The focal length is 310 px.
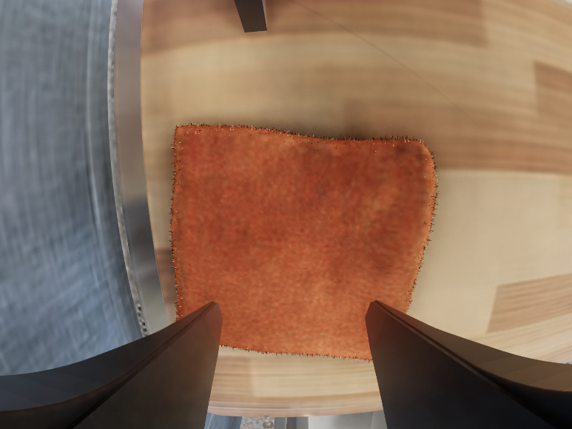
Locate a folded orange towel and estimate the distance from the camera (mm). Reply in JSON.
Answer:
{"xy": [304, 231], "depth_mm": 124}

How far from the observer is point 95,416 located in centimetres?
3.0

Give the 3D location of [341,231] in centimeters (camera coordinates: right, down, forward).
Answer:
(2.1, 0.7, 11.9)

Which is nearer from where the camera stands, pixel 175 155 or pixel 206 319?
pixel 206 319

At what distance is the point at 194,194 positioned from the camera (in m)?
0.122

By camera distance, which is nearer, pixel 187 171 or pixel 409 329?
pixel 409 329

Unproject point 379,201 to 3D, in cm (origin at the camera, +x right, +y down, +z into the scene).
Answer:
(3.3, -0.5, 10.6)

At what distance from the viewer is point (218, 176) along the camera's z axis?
120 mm

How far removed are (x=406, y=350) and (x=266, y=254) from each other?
0.071 meters

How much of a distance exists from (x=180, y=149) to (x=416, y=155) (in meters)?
0.089

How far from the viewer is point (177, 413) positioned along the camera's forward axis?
5.8 cm

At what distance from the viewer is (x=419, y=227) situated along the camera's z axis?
0.342 ft

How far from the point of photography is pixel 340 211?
11.5 centimetres

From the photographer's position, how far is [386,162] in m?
0.105

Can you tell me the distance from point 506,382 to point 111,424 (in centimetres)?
5.9

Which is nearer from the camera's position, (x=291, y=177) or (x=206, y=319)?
(x=206, y=319)

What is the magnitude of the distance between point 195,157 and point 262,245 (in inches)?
1.74

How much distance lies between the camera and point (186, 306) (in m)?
0.133
